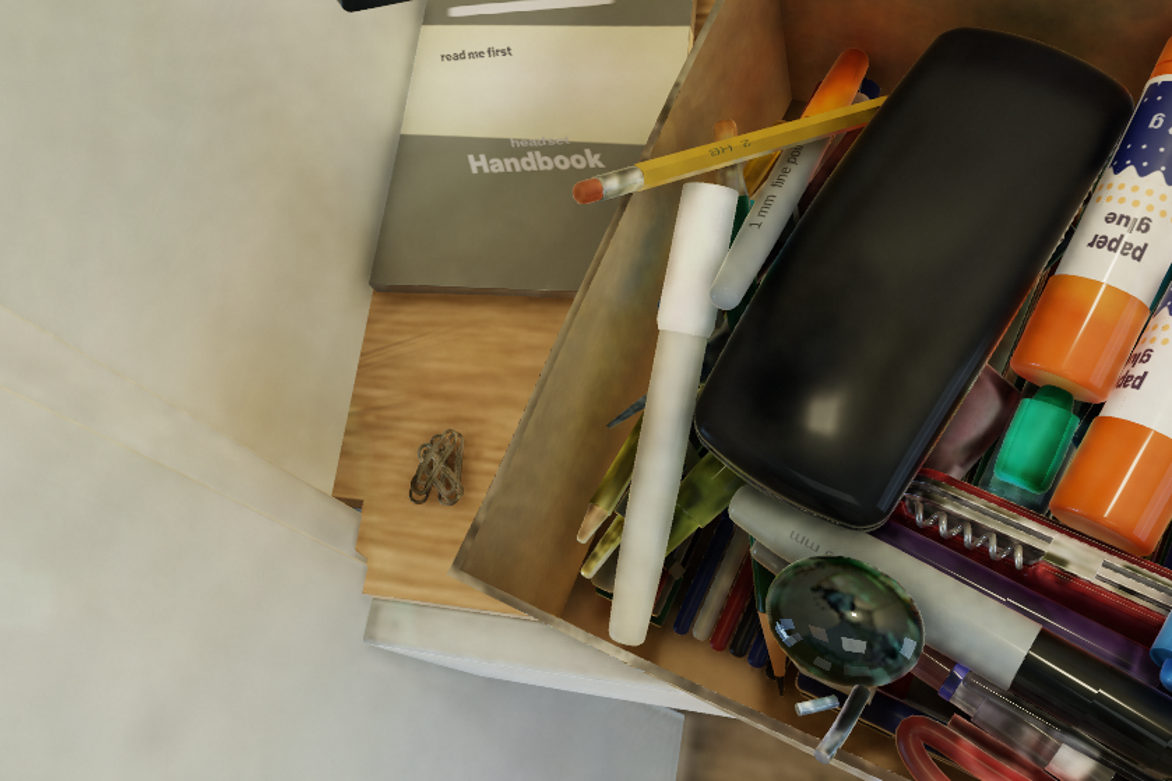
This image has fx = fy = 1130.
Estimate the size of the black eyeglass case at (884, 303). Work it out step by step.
Real size: about 15.7 cm
Opposite edges: (767, 495), (1045, 43)
Apparent size = sqrt((1045 - 767)^2 + (495 - 43)^2) = 531 px
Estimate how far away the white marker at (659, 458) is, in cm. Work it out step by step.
Real size: about 9.1 cm
Opposite edges: (625, 643), (683, 332)
Apparent size = sqrt((683 - 625)^2 + (643 - 332)^2) = 316 px
Depth = focal length * real size / apparent size = 1130 * 9.1 / 316 = 32.5 cm
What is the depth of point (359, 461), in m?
0.447
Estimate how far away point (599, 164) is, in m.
0.451
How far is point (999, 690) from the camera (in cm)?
28.3
